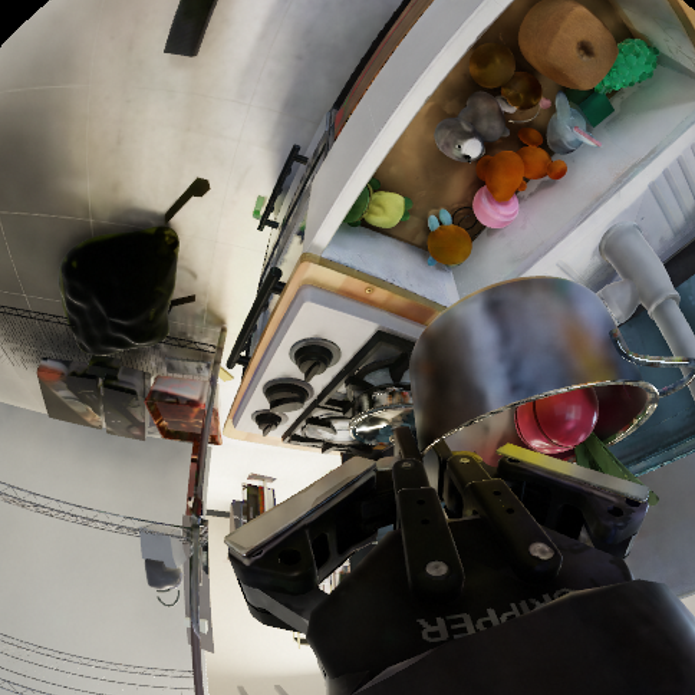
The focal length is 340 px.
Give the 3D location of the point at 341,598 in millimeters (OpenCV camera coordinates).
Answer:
(-2, 54, 61)

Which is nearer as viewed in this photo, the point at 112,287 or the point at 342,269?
the point at 342,269

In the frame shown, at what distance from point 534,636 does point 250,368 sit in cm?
37.0

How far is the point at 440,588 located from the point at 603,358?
0.10m

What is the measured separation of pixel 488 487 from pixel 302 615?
6.4 centimetres

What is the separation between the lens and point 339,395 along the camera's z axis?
1.279 feet

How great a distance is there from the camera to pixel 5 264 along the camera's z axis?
2.578 ft

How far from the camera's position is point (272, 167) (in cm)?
72.4

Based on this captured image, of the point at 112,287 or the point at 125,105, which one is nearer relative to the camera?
the point at 125,105

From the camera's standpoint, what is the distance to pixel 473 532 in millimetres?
79

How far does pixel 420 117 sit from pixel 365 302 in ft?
0.55

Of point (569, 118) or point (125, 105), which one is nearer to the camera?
point (569, 118)

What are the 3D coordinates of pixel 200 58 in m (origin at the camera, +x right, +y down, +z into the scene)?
(-0.304, -0.599, 0.485)

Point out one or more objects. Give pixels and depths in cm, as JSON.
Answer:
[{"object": "stove knob", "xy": [280, 395], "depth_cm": 36.3}, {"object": "orange-brown plush toy", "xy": [457, 249], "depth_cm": 30.9}, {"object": "orange plush toy", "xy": [506, 178], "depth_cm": 23.9}]

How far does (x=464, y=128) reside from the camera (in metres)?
0.21

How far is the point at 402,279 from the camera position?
304mm

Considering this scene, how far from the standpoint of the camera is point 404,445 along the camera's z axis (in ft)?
0.45

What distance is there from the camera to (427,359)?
151 millimetres
